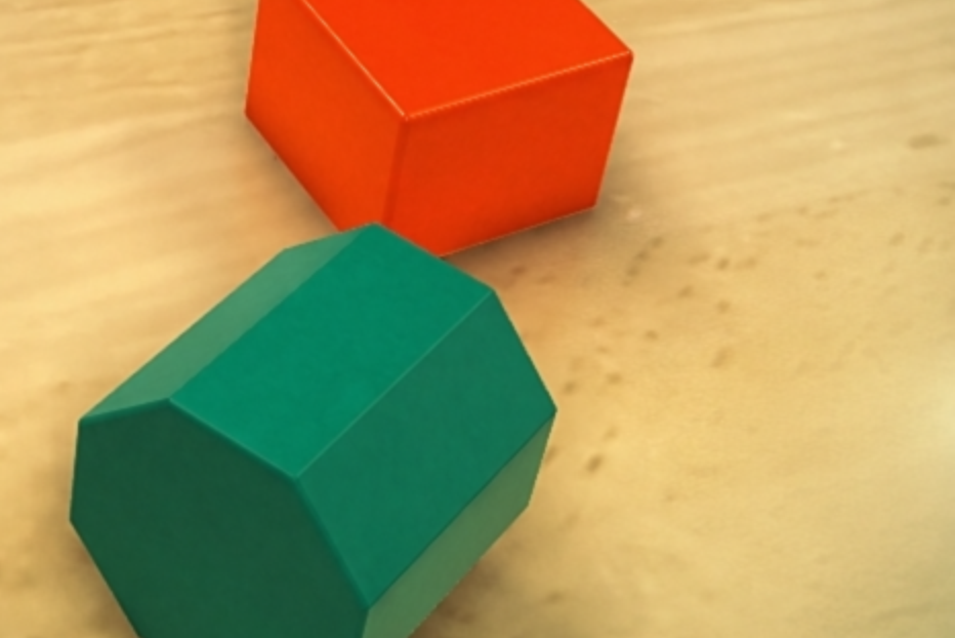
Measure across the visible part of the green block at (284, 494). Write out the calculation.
Physical span ≈ 5.2 cm
Endpoints: (129, 624), (505, 311)
Apparent span = sqrt((505 - 129)^2 + (624 - 311)^2) = 489 px
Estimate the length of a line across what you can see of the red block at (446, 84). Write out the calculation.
Physical span ≈ 5.2 cm
Endpoints: (256, 130), (622, 42)
Apparent span = sqrt((622 - 256)^2 + (130 - 42)^2) = 376 px
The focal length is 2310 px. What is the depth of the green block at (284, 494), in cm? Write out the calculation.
Distance = focal length * physical span / apparent span = 2310 * 5.2 / 489 = 24.6 cm
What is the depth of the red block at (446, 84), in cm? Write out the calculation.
Distance = focal length * physical span / apparent span = 2310 * 5.2 / 376 = 31.9 cm
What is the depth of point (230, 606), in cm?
23.7
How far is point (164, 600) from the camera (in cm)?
24.3
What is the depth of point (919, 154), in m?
0.335
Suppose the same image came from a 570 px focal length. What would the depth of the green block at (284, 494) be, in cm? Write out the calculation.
Distance = focal length * physical span / apparent span = 570 * 5.2 / 489 = 6.1 cm
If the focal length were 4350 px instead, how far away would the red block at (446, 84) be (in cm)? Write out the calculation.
Distance = focal length * physical span / apparent span = 4350 * 5.2 / 376 = 60.2 cm
